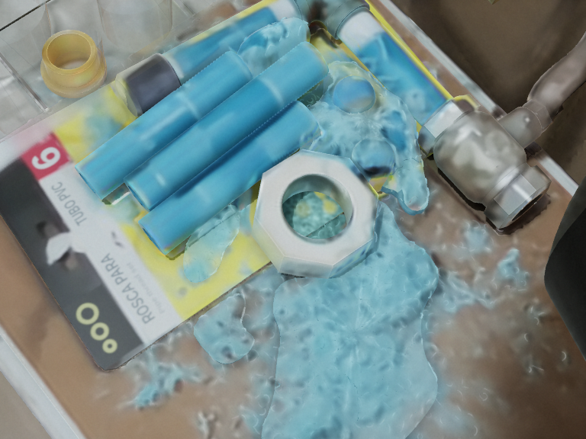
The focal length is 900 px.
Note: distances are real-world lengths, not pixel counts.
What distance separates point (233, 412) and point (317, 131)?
0.141 meters

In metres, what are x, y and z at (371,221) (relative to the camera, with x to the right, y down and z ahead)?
(0.037, 0.001, 0.428)

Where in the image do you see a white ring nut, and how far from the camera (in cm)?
[301,248], 41.9 cm

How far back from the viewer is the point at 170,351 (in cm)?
42.3

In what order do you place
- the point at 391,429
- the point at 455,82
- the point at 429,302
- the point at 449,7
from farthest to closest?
the point at 449,7
the point at 455,82
the point at 429,302
the point at 391,429

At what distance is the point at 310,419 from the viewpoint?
40.8cm

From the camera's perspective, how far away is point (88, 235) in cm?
43.8

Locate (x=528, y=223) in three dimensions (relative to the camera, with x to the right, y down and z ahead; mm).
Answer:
(121, 2, 464)

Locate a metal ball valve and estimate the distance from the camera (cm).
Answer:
(468, 145), 43.9 cm

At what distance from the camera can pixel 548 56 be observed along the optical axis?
0.515 m

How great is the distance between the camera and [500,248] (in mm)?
458

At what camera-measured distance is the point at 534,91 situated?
463 millimetres

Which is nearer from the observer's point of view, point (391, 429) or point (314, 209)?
point (391, 429)

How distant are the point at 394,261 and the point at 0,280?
189mm

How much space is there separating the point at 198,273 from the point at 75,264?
0.059 m

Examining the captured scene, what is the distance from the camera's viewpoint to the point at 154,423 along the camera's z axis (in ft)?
1.344

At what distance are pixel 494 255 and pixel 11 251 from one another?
0.781 ft

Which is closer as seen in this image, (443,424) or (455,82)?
(443,424)

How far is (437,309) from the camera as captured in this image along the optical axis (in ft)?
1.452
